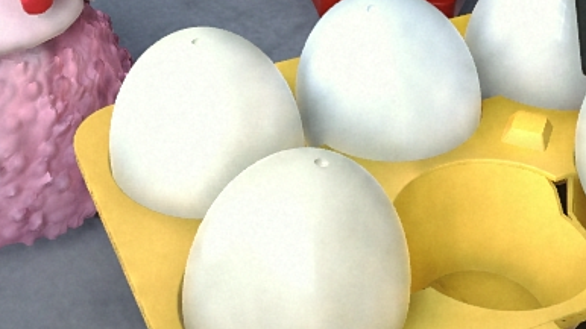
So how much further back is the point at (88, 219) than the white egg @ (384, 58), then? The gap is 38 millimeters.
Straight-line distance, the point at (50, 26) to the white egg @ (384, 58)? It's about 74 millimeters.
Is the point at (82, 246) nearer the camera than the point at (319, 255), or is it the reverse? That would be the point at (319, 255).
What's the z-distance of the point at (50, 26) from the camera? It's 226 millimeters away.
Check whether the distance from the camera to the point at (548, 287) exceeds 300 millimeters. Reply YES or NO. NO.
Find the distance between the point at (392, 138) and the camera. About 214 millimeters.
